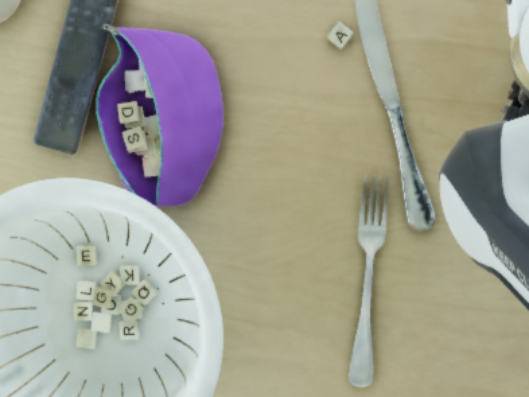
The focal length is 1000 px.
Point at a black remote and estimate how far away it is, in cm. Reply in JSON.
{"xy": [84, 14], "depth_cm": 96.0}
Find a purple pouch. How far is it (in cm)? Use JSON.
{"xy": [185, 78], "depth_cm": 93.8}
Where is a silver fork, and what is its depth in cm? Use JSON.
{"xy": [364, 365], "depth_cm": 98.0}
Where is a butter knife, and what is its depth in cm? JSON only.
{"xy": [381, 71], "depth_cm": 94.5}
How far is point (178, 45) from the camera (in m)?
0.941
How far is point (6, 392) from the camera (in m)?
0.944
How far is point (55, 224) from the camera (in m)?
0.957
